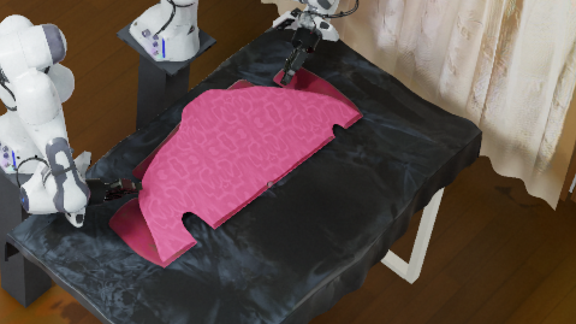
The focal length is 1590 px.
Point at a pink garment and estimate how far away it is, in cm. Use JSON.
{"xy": [219, 127], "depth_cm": 459.4}
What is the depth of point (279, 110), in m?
4.676
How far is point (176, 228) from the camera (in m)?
4.401
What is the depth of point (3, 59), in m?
3.905
